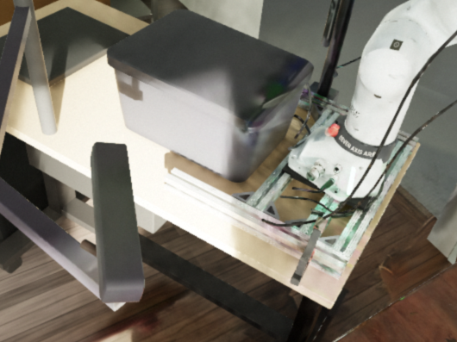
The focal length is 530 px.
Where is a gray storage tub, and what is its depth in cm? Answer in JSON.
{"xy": [239, 77], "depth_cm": 113.3}
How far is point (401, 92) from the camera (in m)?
0.910
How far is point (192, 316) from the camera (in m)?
1.806
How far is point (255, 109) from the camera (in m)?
1.061
